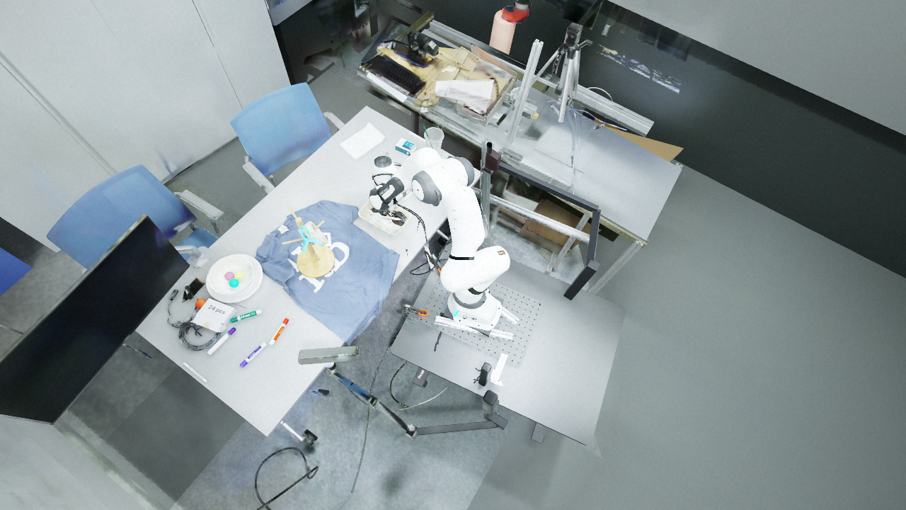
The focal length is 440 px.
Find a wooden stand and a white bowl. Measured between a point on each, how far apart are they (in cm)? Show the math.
Wooden stand: pixel (314, 259), depth ≈ 190.2 cm
White bowl: pixel (219, 281), depth ≈ 183.7 cm
Offset across the image ≈ 39.3 cm
Depth offset = 190.2 - 183.7 = 6.5 cm
Straight-line distance = sqrt(offset across the image^2 + depth offset^2) = sqrt(39.3^2 + 6.5^2) = 39.8 cm
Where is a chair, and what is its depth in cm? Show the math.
Position in the image: (268, 134)
Opposite edges: (245, 160), (314, 97)
Apparent size = sqrt((314 - 245)^2 + (160 - 97)^2) = 93 px
Real size ≈ 49.1 cm
Distance from the camera = focal length * real size / apparent size = 440 * 49.1 / 93 = 232.3 cm
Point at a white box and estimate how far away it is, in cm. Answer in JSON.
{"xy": [216, 317], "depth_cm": 176.0}
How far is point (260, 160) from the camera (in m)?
2.322
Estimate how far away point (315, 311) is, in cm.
183.7
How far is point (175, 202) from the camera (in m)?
2.119
